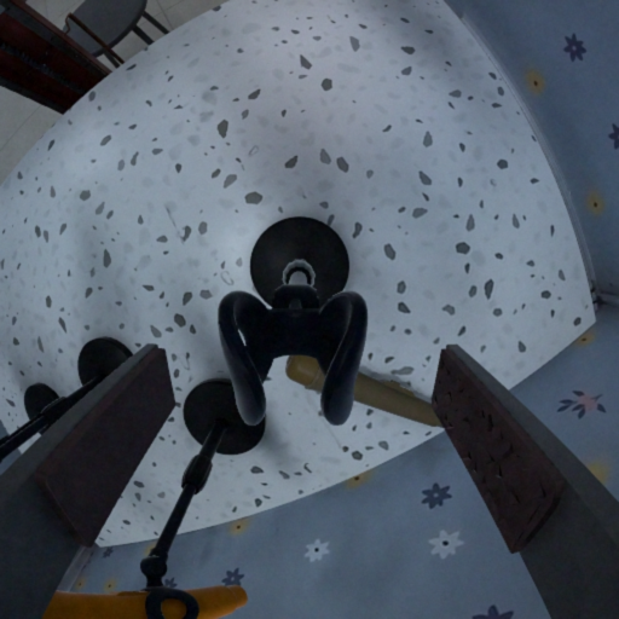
Is the gap between the fingertips and the black stand seen at (296, 268) smaller than 20 centimeters? yes
What lateral and vertical jog brings the TCP onto the line toward the spot at (372, 119)? Answer in centimetres. right 7.9 centimeters; up 16.8 centimeters
How far forward until the jaws are level with the spot at (184, 262)? Answer in centimetres. 29.5 centimeters
Relative to my fingertips, how far to the side is the spot at (388, 105)? Answer in centimetres. right 10.0 centimeters
In the gripper frame, how far must I translate up or down so I'm aligned with the spot at (388, 105)? Answer in centimetres. up 18.9 centimeters
Relative to my fingertips, how far to the side is the spot at (184, 262)? Answer in centimetres. left 15.1 centimeters
Tell me how much farther the gripper must advance to line up with the spot at (388, 105). Answer in centimetres. 31.6 centimeters
